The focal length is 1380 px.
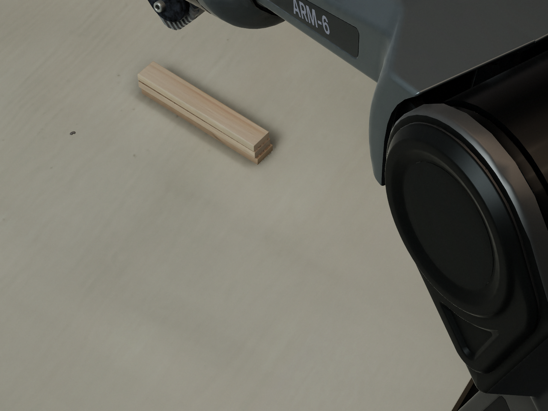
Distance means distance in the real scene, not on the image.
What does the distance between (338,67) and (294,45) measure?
40 millimetres

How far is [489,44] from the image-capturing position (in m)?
0.373

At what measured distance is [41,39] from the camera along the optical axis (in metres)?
1.023

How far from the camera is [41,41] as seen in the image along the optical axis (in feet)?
3.352

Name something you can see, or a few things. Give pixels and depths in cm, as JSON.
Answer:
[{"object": "wooden stick", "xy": [193, 117], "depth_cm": 96.2}]

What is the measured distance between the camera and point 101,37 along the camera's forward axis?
1.025 meters

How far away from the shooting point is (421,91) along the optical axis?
359mm

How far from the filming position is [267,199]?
3.051 feet

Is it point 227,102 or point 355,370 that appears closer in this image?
point 355,370

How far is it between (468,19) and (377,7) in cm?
3.0

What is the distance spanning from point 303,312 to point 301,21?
448 millimetres

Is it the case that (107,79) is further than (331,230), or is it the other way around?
(107,79)

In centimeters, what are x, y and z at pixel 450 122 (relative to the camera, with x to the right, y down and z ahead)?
(4.4, -2.1, 34.4)

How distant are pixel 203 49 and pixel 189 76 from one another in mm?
30

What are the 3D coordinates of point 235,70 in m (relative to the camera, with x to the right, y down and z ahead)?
(-0.028, -0.098, 1.004)

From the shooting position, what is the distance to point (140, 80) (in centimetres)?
97.8

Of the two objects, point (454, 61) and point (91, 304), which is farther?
point (91, 304)

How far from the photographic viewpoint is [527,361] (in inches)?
14.43
